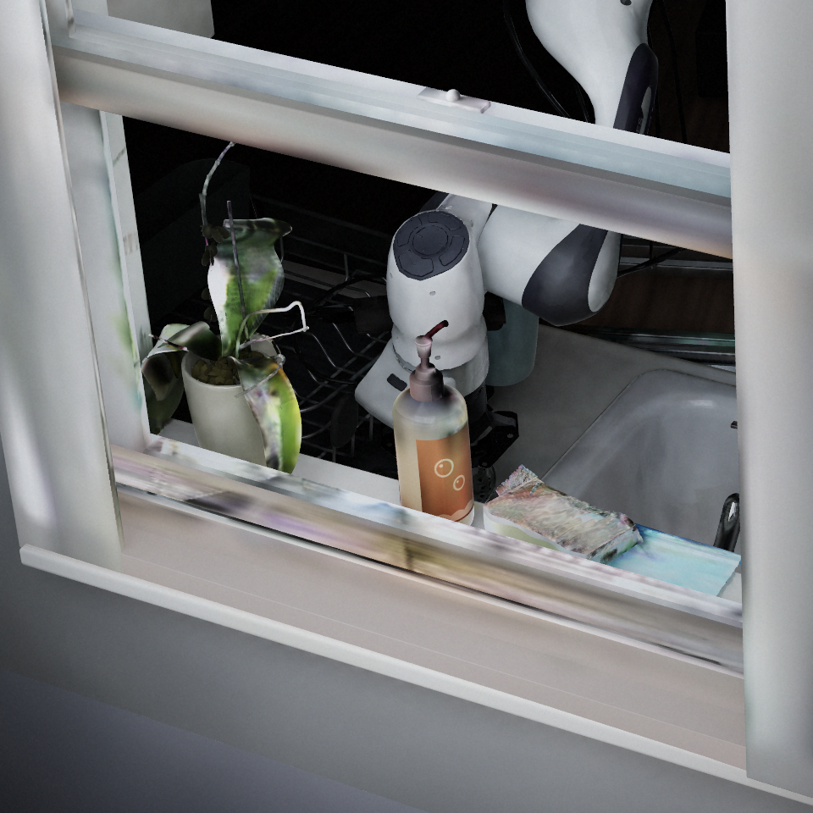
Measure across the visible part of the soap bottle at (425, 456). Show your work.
Actual span ≈ 6.1 cm
Endpoints: (396, 459), (470, 453)
Span in the image = sqrt((470 - 396)^2 + (459 - 453)^2) = 74 px
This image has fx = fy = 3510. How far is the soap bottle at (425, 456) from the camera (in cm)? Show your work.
Distance from the camera = focal length * actual span / span in the image = 3510 * 6.1 / 74 = 289.3 cm
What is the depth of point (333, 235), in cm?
366.4
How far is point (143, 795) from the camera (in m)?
3.14
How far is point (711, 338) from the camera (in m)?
3.68
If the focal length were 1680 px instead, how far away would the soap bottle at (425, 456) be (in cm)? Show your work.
Distance from the camera = focal length * actual span / span in the image = 1680 * 6.1 / 74 = 138.5 cm
